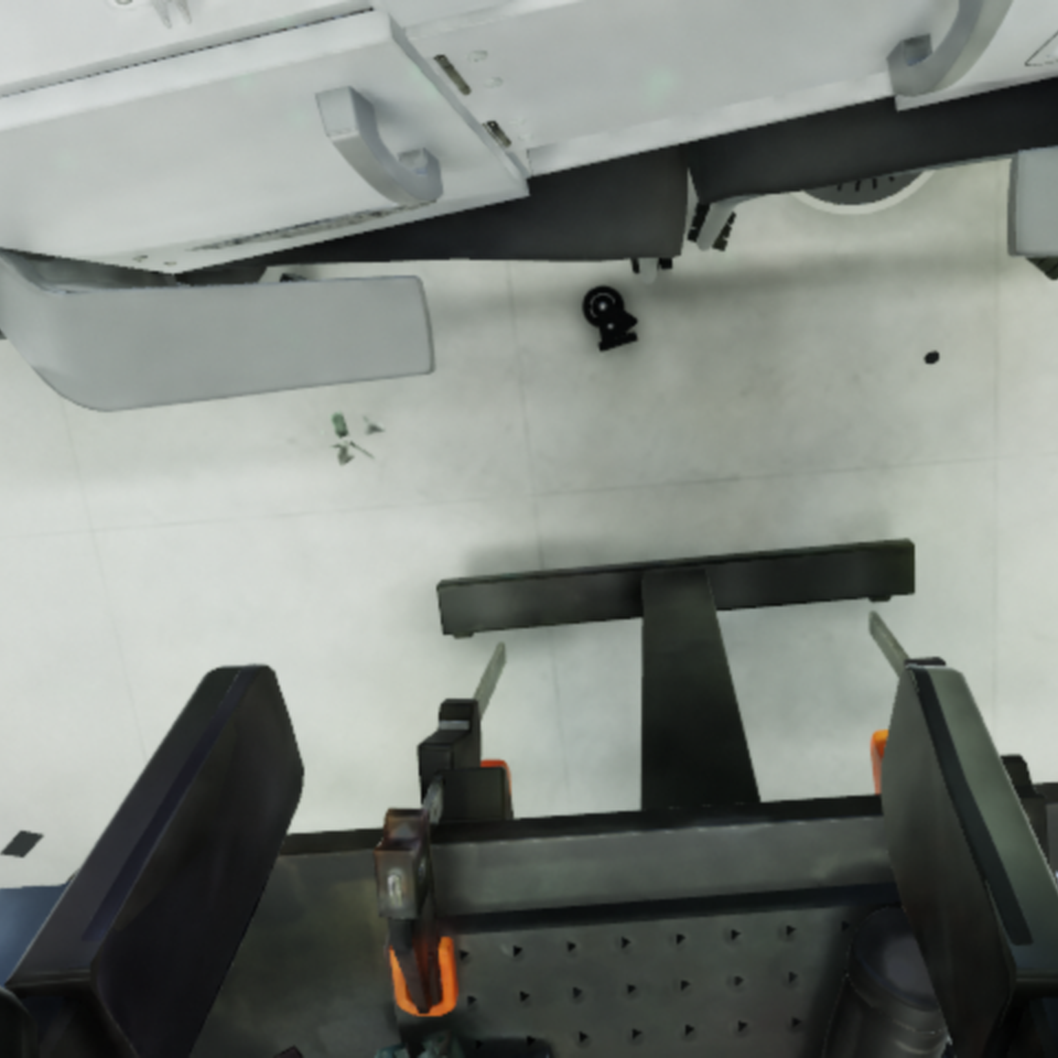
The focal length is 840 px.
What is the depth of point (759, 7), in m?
0.31
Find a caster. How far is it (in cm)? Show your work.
Location: (600, 300)
Opposite edges: (595, 286), (623, 345)
Size in pixels = √((623 − 595)² + (345 − 286)²) = 65 px
Real size ≈ 7.9 cm
Distance = focal length × real size ÷ size in pixels = 840 × 7.9 ÷ 65 = 102.1 cm
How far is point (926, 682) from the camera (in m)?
0.09
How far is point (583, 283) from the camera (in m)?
1.05
